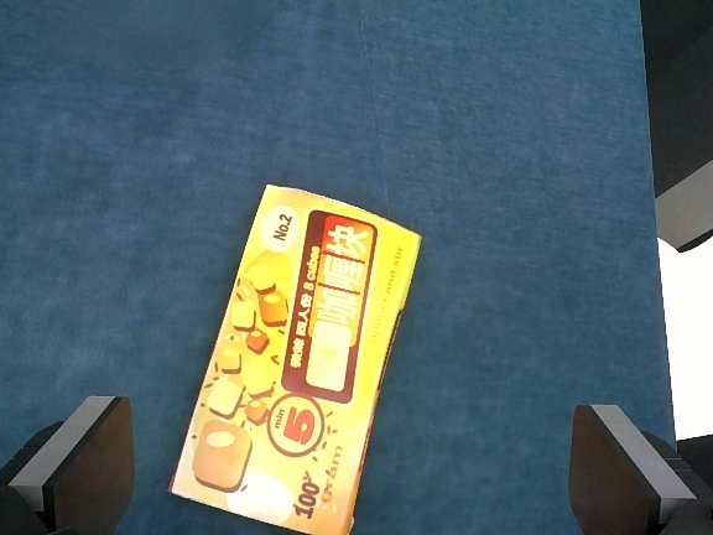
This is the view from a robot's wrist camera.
[request] Would the yellow food box at (324, 343) be more than 730 mm from the camera in this shot?
[reply] No.
[request] distance the spot at (157, 425) and the yellow food box at (324, 343)
Report lengths in mm.
[reply] 83 mm.
[request] Which is nearer to us in this shot, the spot at (305, 509) or the spot at (540, 346)?
[reply] The spot at (305, 509).
[request] How far would I have to move to get from the spot at (305, 509) to the spot at (540, 346) in a straight line in mm?
[reply] 150 mm.
